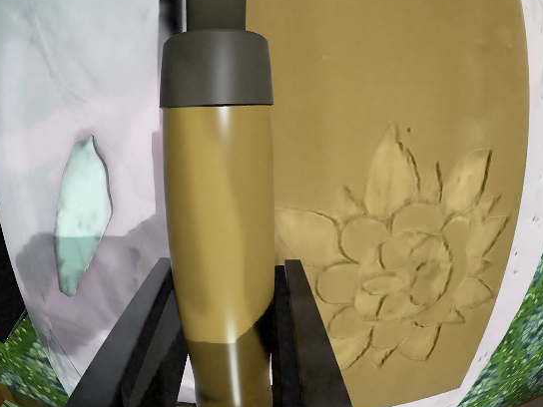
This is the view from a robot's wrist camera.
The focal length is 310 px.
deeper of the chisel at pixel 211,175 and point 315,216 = point 315,216
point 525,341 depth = 95 cm
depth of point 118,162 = 16 cm
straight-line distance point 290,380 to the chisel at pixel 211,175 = 3 cm
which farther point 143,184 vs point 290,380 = point 143,184
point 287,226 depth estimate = 16 cm
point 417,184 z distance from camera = 15 cm
